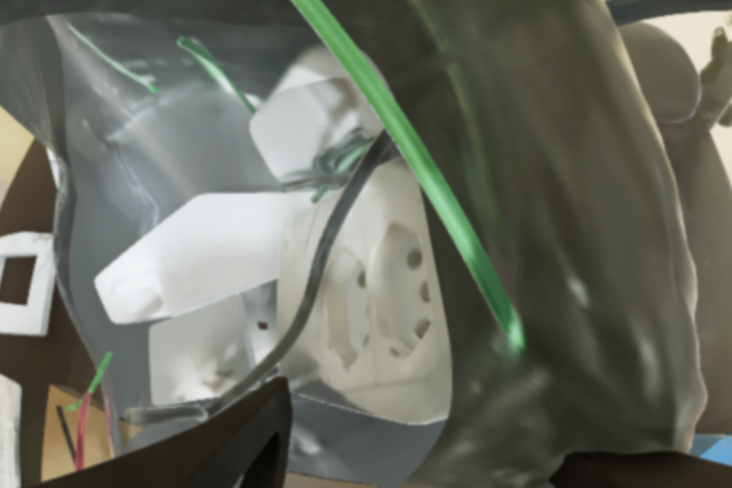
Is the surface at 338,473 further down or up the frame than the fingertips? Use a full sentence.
The surface at 338,473 is further down in the frame.
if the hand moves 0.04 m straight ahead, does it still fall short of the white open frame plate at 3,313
yep
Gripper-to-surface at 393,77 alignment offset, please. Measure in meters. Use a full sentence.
You point straight at the surface at 393,77 after moving 0.001 m to the right and 0.077 m up.
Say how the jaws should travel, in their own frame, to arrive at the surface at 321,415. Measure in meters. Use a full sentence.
The move that takes the tool tip to the surface at 321,415, in its own frame, is 0.026 m to the left, 0.052 m down and 0.044 m forward.
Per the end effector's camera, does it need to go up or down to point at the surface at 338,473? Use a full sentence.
For the jaws to point directly at the surface at 338,473, the camera frame direction is down.
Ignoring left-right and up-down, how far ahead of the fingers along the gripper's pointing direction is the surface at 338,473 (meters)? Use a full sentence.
The surface at 338,473 lies ahead of the gripper tips, along the gripper axis, by 0.024 m.
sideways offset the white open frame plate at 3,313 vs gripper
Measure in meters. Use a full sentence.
Centering the tool tip on the white open frame plate at 3,313 calls for a sideways translation of 0.288 m to the left.
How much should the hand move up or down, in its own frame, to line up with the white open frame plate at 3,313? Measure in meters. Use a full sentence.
In the gripper's frame, the vertical correction needed to align with the white open frame plate at 3,313 is 0.051 m down.
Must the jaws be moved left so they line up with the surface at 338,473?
yep
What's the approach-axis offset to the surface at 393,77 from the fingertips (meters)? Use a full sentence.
Counting only the direction the gripper points, the surface at 393,77 is ahead of the jaw tips by 0.007 m.
